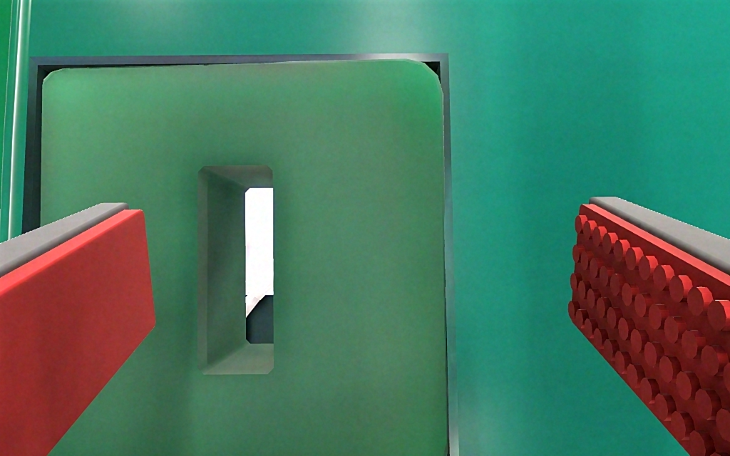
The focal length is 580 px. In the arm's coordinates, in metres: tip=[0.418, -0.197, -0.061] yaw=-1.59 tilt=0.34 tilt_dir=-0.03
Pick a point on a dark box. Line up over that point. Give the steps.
Dark box: pixel (35, 129)
Going straight down, the gripper lands at: (360, 259)
Error right in the picture ≈ -0.081 m
Error up in the picture ≈ 0.033 m
Picture right, in the arm's axes = (cos(yaw), sin(yaw)) = (cos(-1.59), sin(-1.59)) = (-0.019, -1.000)
Picture up, in the arm's axes = (-sin(yaw), cos(yaw)) = (1.000, -0.019)
Move = error right × picture right + error up × picture up = -0.081 × (-0.019, -1.000) + 0.033 × (1.000, -0.019) = (0.035, 0.080) m
New position = tip + move = (0.418, -0.197) + (0.035, 0.080) = (0.453, -0.117) m
Length of the move = √(0.035² + 0.080²) = 0.087 m
Lined up before moving (within 0.02 m)? 0.087 ≥ 0.02, so no
